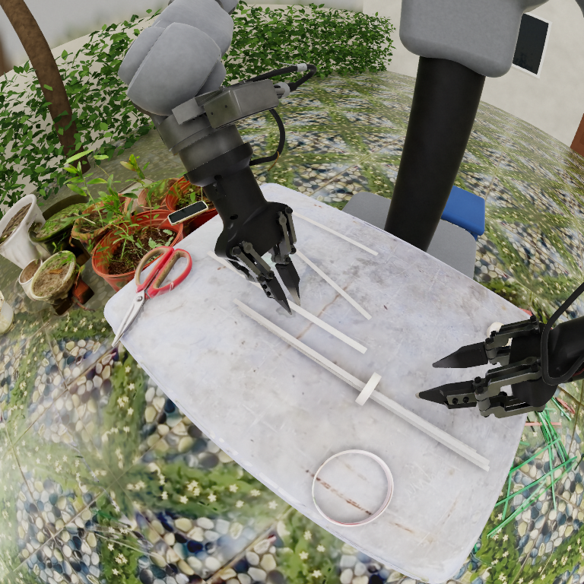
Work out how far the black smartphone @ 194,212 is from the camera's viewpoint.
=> 90.0 cm
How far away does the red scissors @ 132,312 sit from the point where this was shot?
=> 38.7 cm
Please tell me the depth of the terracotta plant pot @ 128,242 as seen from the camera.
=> 96.7 cm
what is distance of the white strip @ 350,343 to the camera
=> 36.2 cm
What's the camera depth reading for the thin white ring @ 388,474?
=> 25.4 cm
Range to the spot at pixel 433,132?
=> 42.4 cm
